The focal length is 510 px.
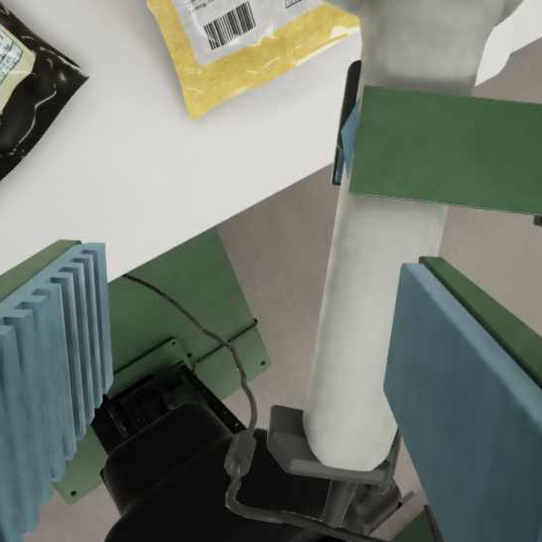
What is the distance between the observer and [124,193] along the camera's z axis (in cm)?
39.8

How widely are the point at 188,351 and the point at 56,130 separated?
74.7 cm

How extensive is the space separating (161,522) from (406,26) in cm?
58.4

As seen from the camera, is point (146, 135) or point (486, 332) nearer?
point (486, 332)

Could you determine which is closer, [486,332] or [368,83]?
[486,332]

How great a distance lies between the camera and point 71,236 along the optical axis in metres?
0.39

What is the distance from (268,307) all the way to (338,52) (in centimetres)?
103.2

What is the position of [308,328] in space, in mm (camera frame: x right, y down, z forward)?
(115, 175, 1551)

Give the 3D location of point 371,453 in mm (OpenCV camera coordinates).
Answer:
(29, 53, 147)

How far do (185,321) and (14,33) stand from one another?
772 mm

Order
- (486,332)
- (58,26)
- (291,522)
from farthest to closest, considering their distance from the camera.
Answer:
(58,26) → (291,522) → (486,332)

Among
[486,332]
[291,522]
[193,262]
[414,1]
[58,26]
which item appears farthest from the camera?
[193,262]

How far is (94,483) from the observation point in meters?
1.02

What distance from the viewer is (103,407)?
3.166 feet

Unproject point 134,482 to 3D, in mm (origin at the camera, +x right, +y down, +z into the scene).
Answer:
(-179, 277, 663)

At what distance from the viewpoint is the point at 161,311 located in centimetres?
100.6

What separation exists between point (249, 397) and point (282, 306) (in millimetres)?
1120

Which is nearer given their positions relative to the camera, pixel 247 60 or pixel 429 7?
pixel 429 7

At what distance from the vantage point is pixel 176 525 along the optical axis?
0.56 metres

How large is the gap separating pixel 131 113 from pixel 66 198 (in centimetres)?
8.0

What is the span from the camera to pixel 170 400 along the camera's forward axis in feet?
3.03

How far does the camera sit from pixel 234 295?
1085 mm

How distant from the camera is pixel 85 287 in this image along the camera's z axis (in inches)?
2.81
